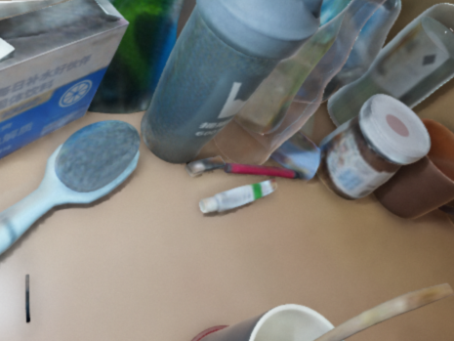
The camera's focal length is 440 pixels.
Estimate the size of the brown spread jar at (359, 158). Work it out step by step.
Real size ≈ 13.2 cm
Edge pixels: (327, 187), (413, 112)
Apparent size = sqrt((413 - 327)^2 + (187 - 112)^2) = 114 px
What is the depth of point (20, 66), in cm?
27.9
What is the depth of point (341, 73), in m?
0.581
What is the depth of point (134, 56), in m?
0.449
